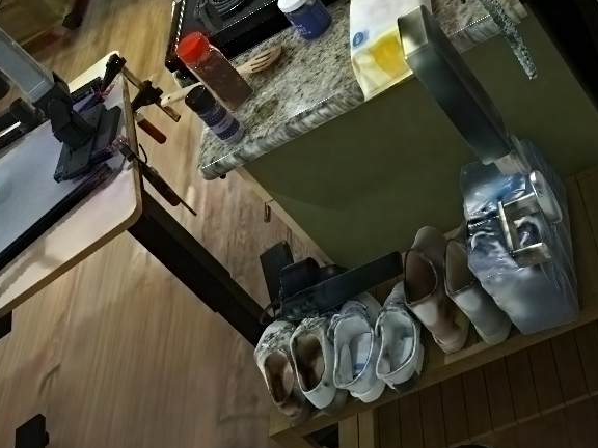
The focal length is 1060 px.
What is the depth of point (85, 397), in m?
3.012
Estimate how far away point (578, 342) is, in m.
1.894
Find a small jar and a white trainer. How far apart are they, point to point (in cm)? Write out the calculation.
Small jar: pixel (235, 128), depth ≈ 178.7 cm
White trainer: pixel (395, 369), depth ≈ 171.8 cm
Offset across the image ≈ 47.2 cm
Depth offset = 178.7 - 171.8 = 6.9 cm
Straight-line distance = sqrt(offset across the image^2 + depth offset^2) = sqrt(47.2^2 + 6.9^2) = 47.7 cm
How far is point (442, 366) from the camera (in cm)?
174.0
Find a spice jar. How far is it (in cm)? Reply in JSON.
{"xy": [235, 91], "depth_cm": 185.7}
